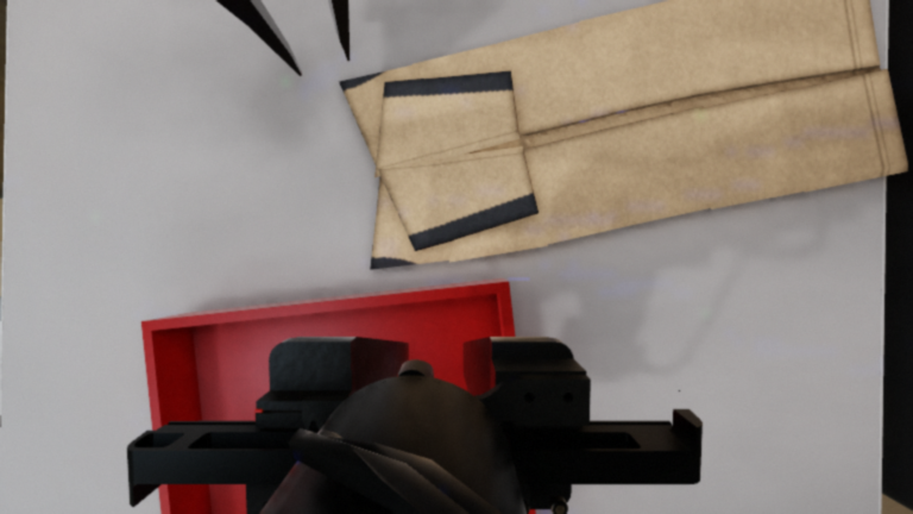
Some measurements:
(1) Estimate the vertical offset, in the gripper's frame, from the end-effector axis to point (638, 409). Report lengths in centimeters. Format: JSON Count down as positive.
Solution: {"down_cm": 7.7}
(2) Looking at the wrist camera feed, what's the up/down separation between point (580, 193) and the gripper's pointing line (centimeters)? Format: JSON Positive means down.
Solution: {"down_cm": -10.3}
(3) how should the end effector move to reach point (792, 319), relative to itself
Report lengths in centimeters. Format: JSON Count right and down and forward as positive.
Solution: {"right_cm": 28.7, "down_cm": 0.0, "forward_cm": 6.8}
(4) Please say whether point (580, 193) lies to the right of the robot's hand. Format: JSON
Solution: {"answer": true}
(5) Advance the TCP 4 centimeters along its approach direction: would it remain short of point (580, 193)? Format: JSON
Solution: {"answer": true}
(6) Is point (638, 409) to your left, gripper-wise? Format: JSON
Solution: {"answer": false}
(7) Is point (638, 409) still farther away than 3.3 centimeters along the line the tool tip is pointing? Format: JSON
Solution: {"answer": true}
